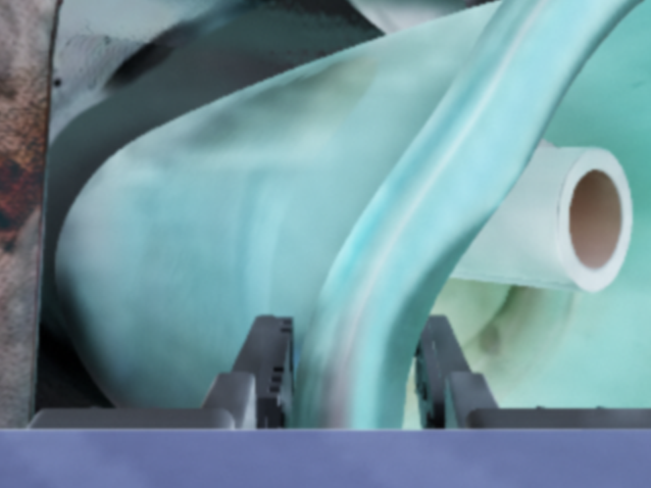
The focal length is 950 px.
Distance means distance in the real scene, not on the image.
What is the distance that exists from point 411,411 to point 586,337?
11.8 centimetres

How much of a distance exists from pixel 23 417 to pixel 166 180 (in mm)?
82

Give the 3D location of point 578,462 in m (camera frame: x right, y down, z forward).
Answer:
(0.027, 0.023, 0.103)

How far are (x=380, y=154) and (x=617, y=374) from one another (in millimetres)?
362

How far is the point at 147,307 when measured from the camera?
0.287 meters

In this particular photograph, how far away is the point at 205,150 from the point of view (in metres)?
0.290

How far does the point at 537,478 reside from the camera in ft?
0.327

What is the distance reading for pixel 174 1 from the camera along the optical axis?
1.380 feet

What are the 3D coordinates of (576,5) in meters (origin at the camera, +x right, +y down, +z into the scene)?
(0.051, -0.048, 0.186)

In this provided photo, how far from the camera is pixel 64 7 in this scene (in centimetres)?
38.9

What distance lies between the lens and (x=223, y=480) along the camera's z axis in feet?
0.329

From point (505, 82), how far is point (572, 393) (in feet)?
1.263

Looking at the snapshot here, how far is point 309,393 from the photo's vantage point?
150 millimetres

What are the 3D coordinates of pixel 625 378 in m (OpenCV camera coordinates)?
(0.166, 0.074, 0.525)

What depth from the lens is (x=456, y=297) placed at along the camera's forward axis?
0.540m

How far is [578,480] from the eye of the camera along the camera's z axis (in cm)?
9.9

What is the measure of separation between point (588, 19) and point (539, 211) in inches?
9.74
